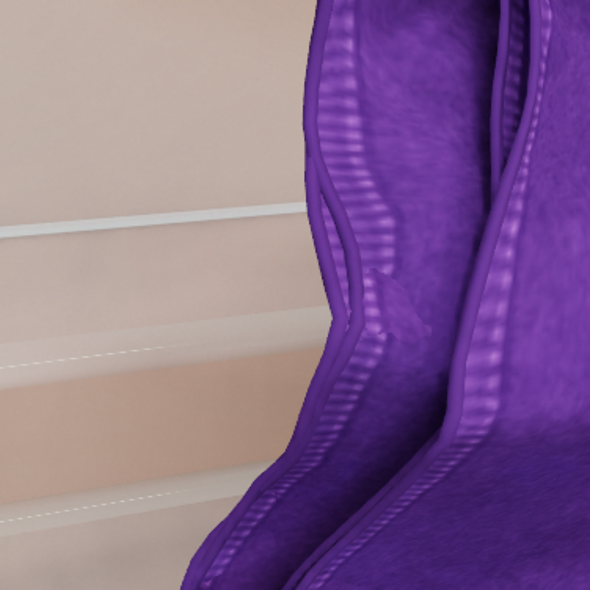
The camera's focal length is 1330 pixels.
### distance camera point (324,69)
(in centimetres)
It's 18 cm away.

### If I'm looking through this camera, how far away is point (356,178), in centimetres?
Its depth is about 18 cm.

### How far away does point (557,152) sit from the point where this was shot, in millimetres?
Somewhere near 183 mm.

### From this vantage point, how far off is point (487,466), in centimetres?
It's 18 cm away.

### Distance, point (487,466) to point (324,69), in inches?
Just about 2 in.

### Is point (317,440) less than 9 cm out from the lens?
nope

